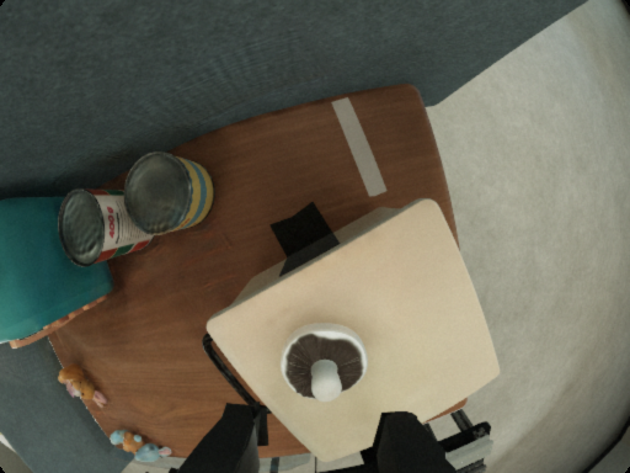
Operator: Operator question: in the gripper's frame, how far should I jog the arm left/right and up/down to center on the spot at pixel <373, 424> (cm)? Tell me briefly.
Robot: Shift 3.9cm right and 7.0cm down.
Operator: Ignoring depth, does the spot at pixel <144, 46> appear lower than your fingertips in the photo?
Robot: No.
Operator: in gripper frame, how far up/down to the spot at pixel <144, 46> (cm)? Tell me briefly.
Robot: Shift 15.4cm up.
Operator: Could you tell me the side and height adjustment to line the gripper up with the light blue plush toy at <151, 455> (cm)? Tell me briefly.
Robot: Shift 24.8cm left and 28.0cm down.
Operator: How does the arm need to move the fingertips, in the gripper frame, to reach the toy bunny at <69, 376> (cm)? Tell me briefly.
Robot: Head 34.7cm left, 14.5cm down and 12.7cm forward.
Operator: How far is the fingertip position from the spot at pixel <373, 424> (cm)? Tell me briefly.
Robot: I'd put it at 10.2cm.
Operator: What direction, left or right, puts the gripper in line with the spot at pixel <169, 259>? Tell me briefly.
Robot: It's left for the spot at pixel <169, 259>.
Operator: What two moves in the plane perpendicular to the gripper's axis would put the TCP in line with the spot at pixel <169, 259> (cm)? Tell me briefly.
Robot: Move the gripper 14.7cm left and 2.5cm up.
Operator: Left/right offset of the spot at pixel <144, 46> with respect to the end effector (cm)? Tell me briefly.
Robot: Something like 7.9cm left.
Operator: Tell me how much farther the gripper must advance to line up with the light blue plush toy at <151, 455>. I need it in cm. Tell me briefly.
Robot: 13.8cm along the approach axis.
